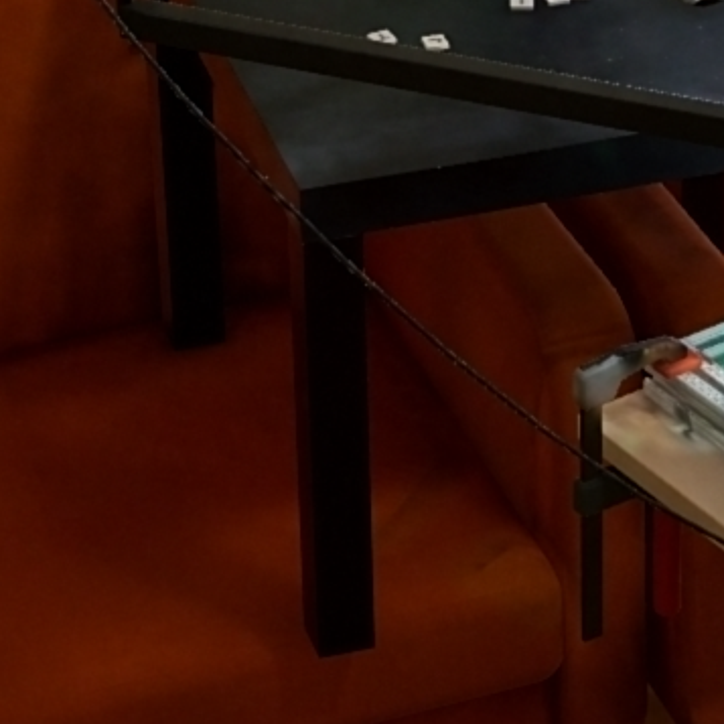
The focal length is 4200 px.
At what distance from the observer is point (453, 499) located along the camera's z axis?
3.691 meters

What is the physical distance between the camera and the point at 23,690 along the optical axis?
11.482 ft

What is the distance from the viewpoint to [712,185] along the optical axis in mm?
3984

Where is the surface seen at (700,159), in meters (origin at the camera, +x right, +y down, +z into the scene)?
(0.271, -0.162, 3.353)

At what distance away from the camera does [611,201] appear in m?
3.685

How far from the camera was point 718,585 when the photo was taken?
3.627 m

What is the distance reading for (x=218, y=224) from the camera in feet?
12.635

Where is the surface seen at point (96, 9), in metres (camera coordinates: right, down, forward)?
(-0.244, -0.324, 3.868)

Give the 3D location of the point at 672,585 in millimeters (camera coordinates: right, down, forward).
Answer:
(245, 176, 3311)

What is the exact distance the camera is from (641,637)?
367.3cm

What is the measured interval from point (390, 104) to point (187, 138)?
1.508ft

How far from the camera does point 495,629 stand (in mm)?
3603

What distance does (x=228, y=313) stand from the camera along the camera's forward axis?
396.5cm
